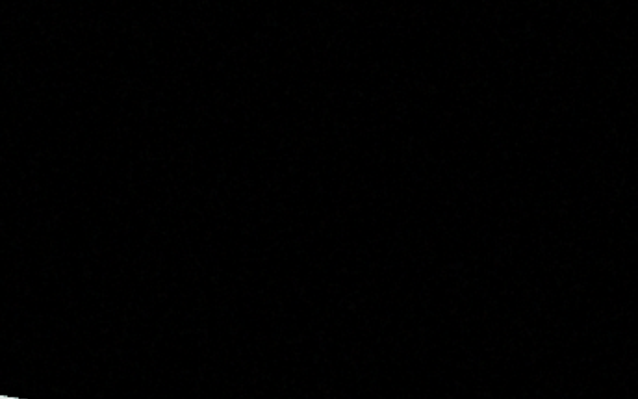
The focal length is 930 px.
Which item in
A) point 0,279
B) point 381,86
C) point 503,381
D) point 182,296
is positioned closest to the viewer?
point 381,86

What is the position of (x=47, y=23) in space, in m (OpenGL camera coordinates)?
(-0.168, 0.109, -0.574)

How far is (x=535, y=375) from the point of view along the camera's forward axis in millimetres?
1050

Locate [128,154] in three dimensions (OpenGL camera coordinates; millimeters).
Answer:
(-139, 33, -677)

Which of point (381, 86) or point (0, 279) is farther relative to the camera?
point (0, 279)

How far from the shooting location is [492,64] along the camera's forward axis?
0.661 meters

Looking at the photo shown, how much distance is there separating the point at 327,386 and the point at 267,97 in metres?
0.451

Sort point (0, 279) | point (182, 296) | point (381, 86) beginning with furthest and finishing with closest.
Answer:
point (182, 296) > point (0, 279) > point (381, 86)

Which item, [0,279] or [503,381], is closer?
[0,279]

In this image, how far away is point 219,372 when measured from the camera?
0.953 metres

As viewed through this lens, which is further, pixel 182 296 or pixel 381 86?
pixel 182 296

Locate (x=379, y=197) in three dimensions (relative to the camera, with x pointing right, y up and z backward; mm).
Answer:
(47, 1, -759)

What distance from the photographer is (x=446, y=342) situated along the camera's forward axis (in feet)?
3.161

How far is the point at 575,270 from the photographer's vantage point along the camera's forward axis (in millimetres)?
886

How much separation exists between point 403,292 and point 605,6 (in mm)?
336

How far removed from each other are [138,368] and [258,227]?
0.254m

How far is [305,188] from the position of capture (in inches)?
29.00

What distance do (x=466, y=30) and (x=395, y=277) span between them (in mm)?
287

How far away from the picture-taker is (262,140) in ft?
2.251

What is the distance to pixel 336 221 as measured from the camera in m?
0.777

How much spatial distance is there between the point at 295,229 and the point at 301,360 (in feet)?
0.748

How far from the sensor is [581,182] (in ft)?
2.563

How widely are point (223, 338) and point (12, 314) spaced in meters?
0.205
